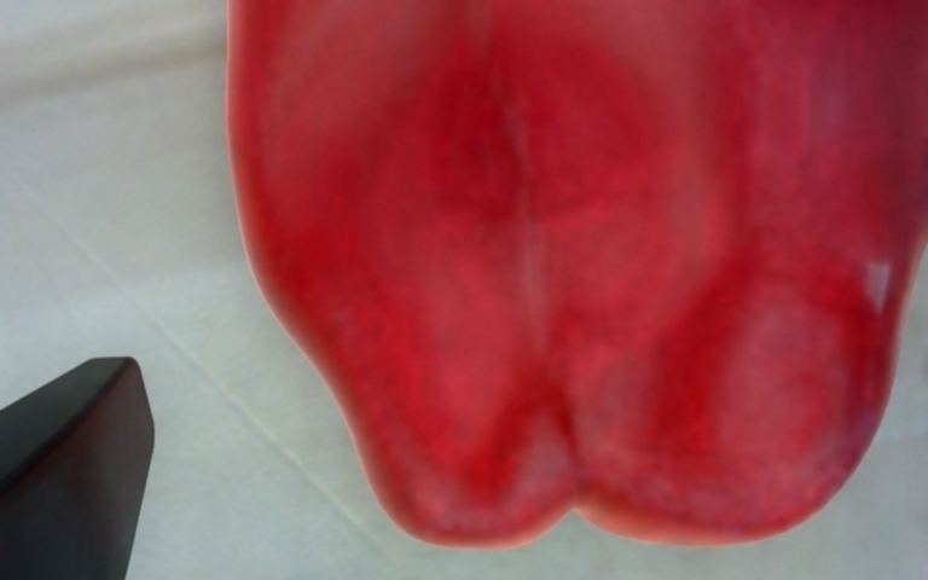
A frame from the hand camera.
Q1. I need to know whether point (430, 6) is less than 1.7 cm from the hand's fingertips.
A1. no

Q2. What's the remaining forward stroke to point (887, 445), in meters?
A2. 0.048 m

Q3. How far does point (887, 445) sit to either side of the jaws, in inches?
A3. 2.3 in to the right

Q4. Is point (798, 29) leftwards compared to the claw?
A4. no

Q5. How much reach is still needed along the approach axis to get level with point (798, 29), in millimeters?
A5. 5 mm

